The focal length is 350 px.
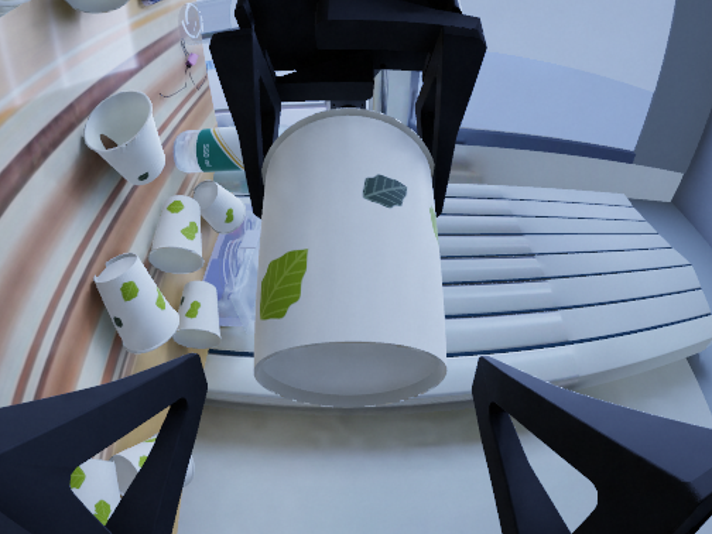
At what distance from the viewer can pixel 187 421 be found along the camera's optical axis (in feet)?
0.275

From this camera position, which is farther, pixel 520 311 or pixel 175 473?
pixel 520 311

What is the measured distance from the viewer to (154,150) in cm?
28.6

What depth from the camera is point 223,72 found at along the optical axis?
11.5 centimetres

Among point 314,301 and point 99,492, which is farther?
point 99,492

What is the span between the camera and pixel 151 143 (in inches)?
10.80

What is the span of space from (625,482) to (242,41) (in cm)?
16.7

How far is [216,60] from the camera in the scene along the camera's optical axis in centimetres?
11.3

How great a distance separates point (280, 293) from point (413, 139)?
77mm

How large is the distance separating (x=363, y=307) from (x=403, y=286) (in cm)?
1.2

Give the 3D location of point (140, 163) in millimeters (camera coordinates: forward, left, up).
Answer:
(277, 207, 96)

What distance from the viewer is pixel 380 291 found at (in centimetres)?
7.7

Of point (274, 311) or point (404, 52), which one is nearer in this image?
point (274, 311)

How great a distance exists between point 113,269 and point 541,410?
0.359 m

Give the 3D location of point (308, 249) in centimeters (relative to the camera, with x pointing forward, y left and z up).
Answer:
(8.4, 1.2, 0.4)

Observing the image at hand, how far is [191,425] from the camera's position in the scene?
8.6 cm

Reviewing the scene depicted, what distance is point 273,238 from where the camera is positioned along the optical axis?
0.312 feet
